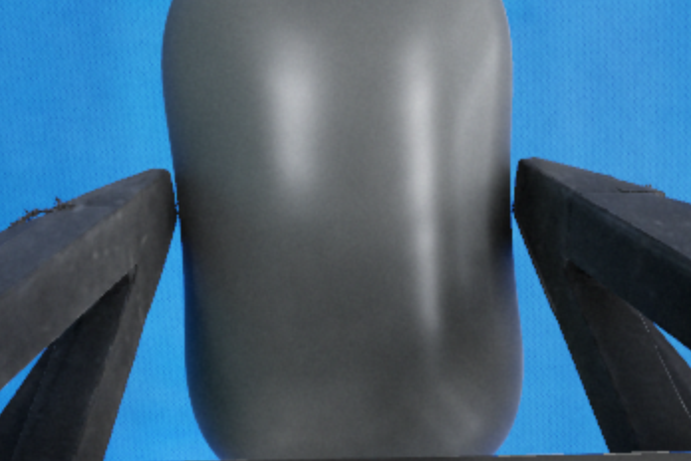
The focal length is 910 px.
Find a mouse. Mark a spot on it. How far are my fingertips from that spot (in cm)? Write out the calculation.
Where the fingertips would meet: at (342, 188), depth ≈ 16.2 cm
Mouse: at (386, 263), depth ≈ 14.7 cm
Ahead = object depth - fingertip depth = 14.7 - 16.2 = -1.5 cm
Right of the fingertips ≈ 0.6 cm
Down from the fingertips ≈ 1.2 cm
Straight-line distance = √(ahead² + right² + down²) = √((-1.5)² + 0.6² + 1.2²) = 2.0 cm
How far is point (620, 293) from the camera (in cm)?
12.0
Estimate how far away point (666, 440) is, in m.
0.121
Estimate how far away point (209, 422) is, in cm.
16.7
